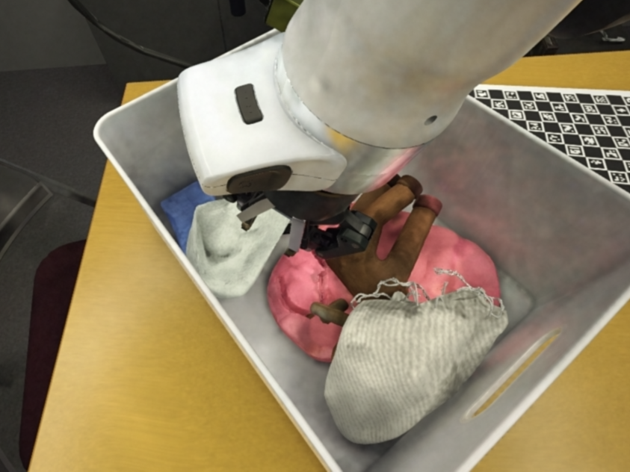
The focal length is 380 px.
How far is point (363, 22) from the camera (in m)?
0.118
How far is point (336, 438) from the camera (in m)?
0.344
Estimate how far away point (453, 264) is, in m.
0.400
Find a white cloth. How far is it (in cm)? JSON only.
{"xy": [407, 352], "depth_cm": 28.4}
